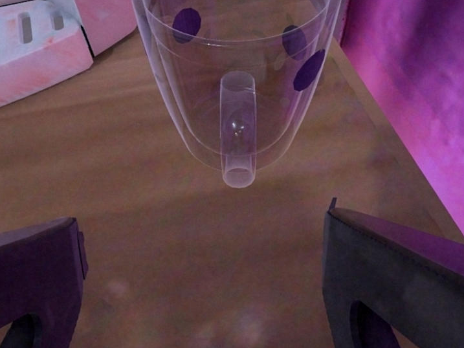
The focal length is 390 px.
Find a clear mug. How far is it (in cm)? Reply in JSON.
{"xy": [235, 13], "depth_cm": 18.3}
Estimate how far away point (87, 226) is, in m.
0.176
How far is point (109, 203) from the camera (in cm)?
18.3
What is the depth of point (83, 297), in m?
0.158
